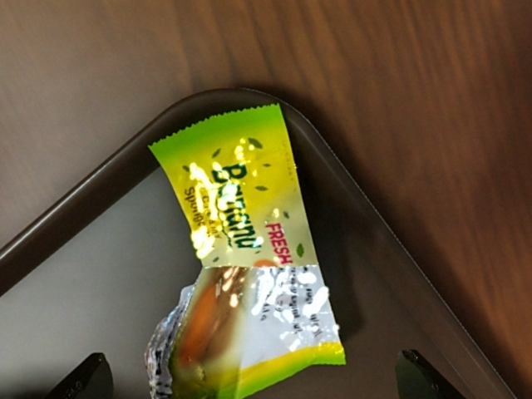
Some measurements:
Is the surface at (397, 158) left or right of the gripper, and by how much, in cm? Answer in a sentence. Laterally, the surface at (397, 158) lies away from the gripper tips by 6.3 centimeters right.
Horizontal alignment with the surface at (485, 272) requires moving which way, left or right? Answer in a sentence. To bring the tool in line with the surface at (485, 272), nudge it right.
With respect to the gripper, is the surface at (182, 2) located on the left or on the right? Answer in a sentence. Relative to the gripper, the surface at (182, 2) is on the left.
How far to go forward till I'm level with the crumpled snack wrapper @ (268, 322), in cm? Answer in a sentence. The remaining forward travel before the fingers are even with the crumpled snack wrapper @ (268, 322) is 5.9 centimeters.
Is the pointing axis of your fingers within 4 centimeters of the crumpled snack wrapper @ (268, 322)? nope
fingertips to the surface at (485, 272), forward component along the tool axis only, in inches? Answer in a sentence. Ignoring sideways offset, the surface at (485, 272) is ahead of the fingertips along the gripper's pointing direction by 3.1 inches.
